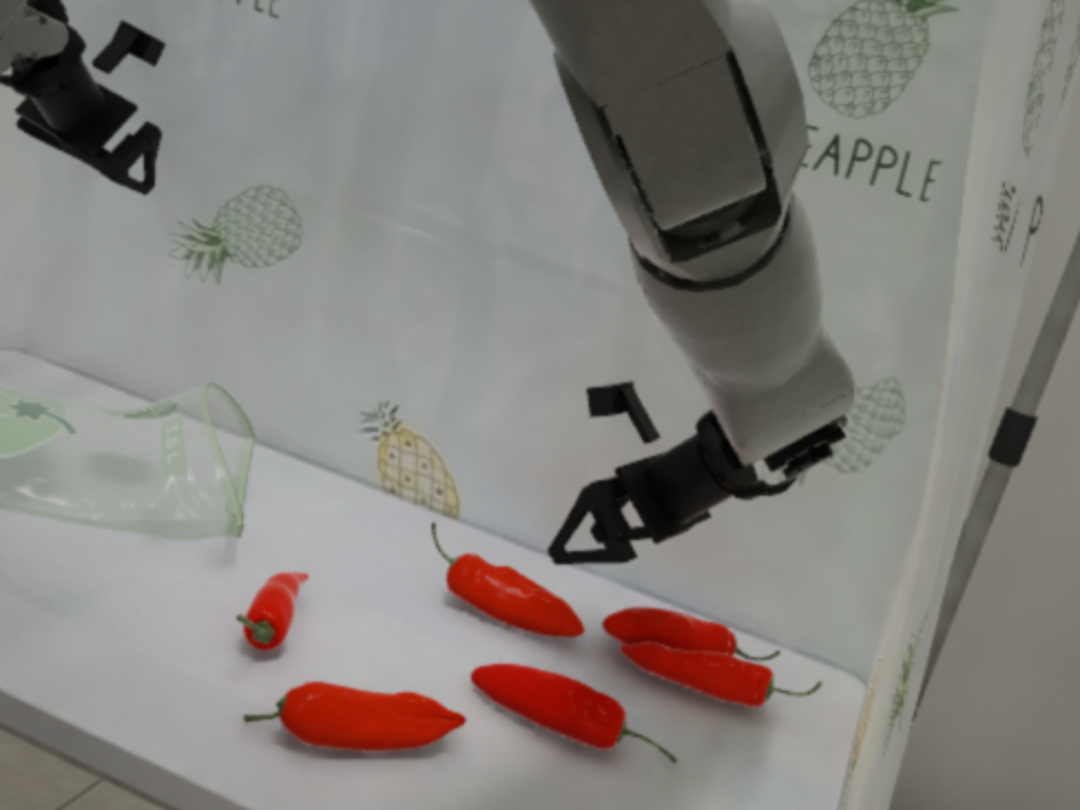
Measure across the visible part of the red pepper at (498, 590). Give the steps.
Physical size ~ 13.1 cm
Endpoints: (447, 561), (577, 636)
Size in pixels = sqrt((577 - 447)**2 + (636 - 561)**2) = 150 px
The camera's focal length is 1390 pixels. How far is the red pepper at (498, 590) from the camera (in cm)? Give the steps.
Distance from the camera = focal length * physical size / size in pixels = 1390 * 13.1 / 150 = 121.4 cm
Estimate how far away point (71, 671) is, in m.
0.950
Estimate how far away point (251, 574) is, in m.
1.177
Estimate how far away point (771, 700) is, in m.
1.207
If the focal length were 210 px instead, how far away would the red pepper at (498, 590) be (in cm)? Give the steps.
Distance from the camera = focal length * physical size / size in pixels = 210 * 13.1 / 150 = 18.3 cm
